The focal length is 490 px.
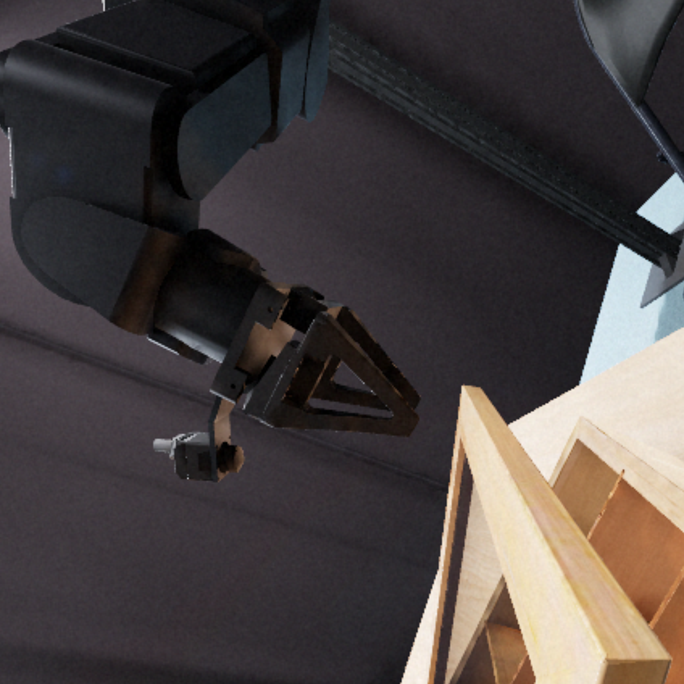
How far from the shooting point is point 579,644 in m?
0.057

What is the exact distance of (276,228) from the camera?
1.723 m

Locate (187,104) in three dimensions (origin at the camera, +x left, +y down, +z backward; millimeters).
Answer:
(58, -106, -334)

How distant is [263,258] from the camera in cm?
169.2

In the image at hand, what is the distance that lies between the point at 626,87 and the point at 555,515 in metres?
0.937

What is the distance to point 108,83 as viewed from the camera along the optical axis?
1.056 ft

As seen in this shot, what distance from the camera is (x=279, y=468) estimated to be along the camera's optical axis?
1579 mm

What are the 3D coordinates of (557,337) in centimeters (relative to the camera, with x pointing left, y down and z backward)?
(-77.0, -1.4, -164.0)

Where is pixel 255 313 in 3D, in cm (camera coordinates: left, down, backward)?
(3.2, -0.6, -29.0)

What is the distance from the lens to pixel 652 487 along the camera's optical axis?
15.7 centimetres

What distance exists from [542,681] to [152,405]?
1.668 meters

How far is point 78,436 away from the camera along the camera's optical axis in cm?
161.5

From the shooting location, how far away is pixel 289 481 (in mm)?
1563

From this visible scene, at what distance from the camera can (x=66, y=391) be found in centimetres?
165.8

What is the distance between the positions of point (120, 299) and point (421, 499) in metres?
1.390
